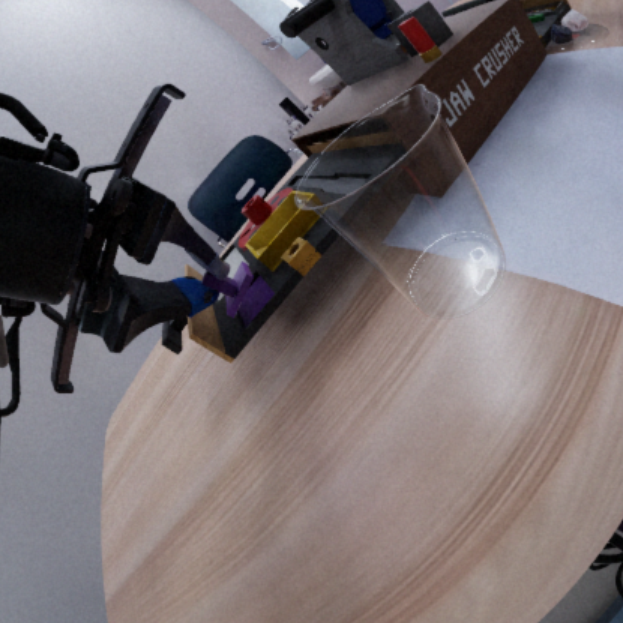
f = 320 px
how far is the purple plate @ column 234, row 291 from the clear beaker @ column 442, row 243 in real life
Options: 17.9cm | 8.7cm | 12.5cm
12.5cm
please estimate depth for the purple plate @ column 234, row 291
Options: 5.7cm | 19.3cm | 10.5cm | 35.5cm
19.3cm
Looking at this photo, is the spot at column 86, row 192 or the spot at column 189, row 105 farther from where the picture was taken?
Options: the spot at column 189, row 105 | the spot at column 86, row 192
the spot at column 189, row 105
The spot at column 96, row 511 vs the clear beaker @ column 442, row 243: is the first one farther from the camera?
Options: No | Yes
Yes
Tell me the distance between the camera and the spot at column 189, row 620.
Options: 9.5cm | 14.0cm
14.0cm
